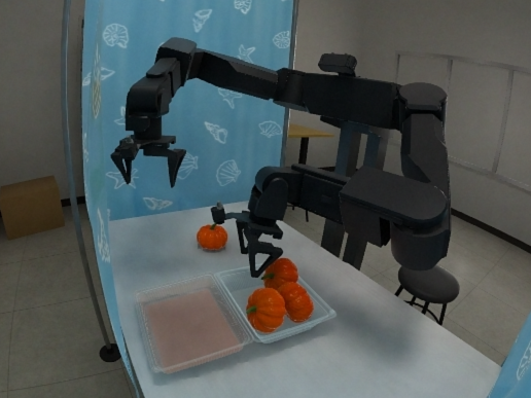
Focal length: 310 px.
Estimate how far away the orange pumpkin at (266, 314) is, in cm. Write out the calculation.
Actual size ≈ 8.7 cm
Endpoints: (266, 288), (266, 333)
Size in the image = 333 − 288 = 45 px
Distance = focal length × actual size ÷ size in the image = 310 × 8.7 ÷ 45 = 59.9 cm
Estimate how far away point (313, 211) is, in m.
0.571
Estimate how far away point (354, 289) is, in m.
0.731
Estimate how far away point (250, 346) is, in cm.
55.0
